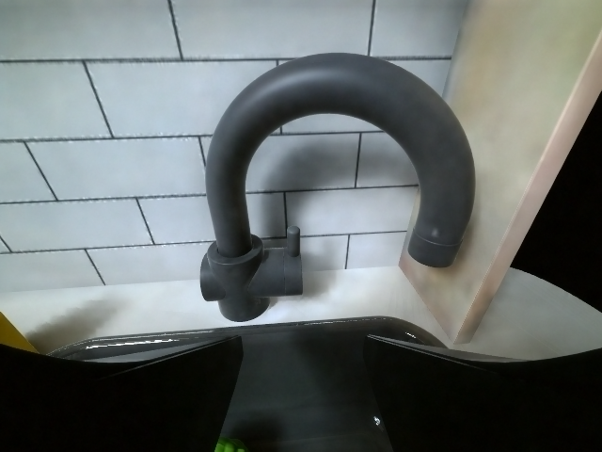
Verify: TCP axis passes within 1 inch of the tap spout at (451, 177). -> no
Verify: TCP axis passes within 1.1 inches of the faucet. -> no
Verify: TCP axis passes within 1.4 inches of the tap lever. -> yes
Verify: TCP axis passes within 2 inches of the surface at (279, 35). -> no
